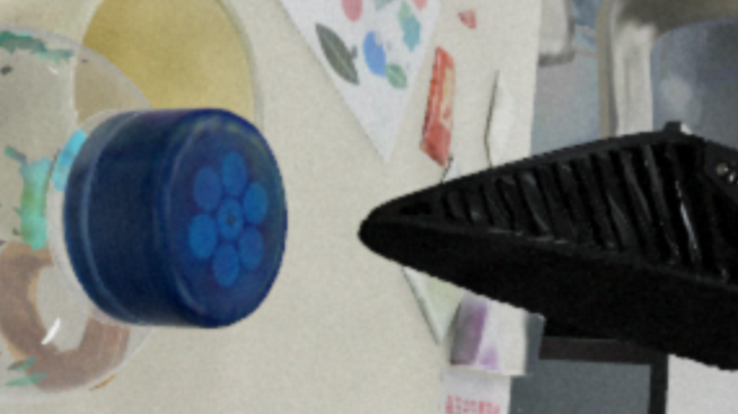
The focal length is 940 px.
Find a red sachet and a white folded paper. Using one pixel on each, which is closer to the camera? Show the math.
Red sachet: at (436, 128), depth: about 68.0 cm
White folded paper: at (506, 102), depth: about 78.2 cm
Compare the depths: 68.0 < 78.2
Answer: red sachet
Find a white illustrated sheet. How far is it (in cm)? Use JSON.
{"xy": [374, 53], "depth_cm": 60.7}
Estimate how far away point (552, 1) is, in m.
1.79
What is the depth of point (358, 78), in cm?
59.2
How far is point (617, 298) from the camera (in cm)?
15.3
